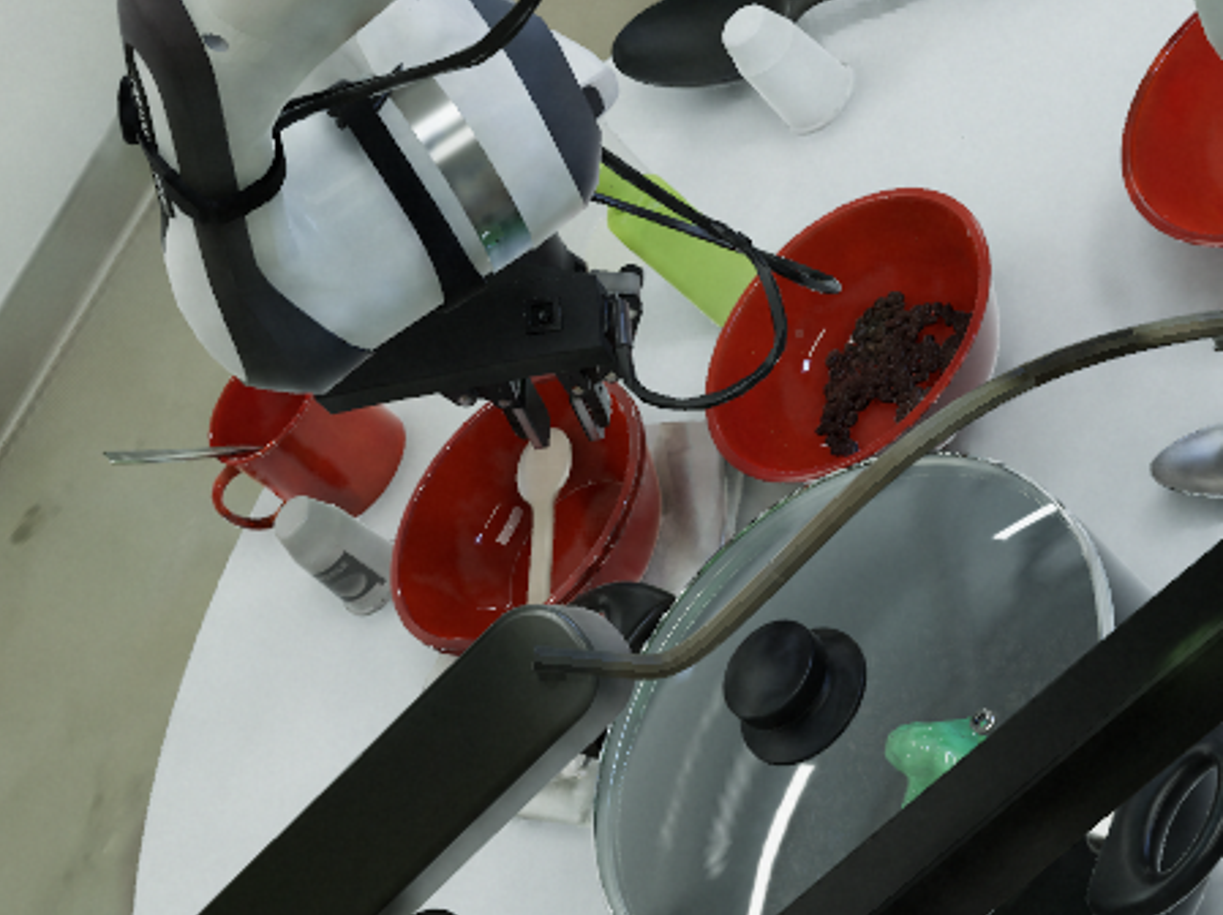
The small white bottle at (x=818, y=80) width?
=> 4 centimeters.
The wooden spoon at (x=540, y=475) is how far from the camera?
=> 155 centimeters.
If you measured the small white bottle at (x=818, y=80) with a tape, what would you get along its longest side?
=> 8 centimeters.
